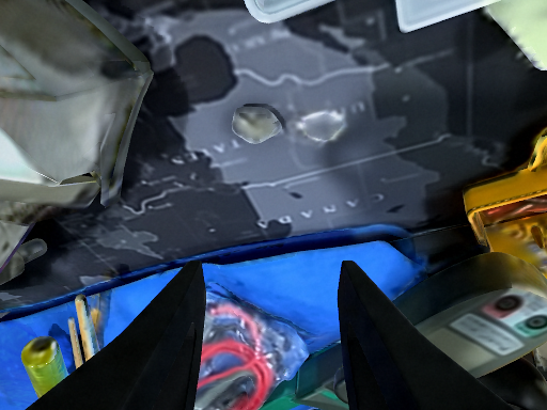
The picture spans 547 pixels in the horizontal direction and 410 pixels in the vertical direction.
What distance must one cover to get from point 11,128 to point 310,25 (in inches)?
3.57

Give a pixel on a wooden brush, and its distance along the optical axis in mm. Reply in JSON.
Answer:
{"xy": [86, 335], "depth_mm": 214}

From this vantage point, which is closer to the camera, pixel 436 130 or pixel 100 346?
pixel 436 130

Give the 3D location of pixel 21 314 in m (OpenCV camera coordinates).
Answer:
(-0.167, 0.073, 0.262)

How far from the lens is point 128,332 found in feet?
0.218

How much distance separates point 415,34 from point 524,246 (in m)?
0.137

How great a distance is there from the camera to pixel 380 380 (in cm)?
6.6

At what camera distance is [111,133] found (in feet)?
0.388

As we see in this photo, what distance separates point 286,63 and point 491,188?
0.104 meters

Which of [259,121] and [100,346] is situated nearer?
[259,121]

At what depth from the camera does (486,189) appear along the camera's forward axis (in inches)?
6.71

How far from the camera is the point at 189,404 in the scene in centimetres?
8.7

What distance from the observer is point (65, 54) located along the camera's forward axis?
10.6 centimetres

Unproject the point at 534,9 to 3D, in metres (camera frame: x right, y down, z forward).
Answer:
(0.076, -0.057, 0.115)

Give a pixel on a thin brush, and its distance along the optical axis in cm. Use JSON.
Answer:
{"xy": [76, 352], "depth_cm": 23.2}

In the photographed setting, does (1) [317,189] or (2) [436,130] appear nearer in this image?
(2) [436,130]

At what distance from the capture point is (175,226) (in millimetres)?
198

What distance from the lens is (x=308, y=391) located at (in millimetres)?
222

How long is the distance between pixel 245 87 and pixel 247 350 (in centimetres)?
13.8
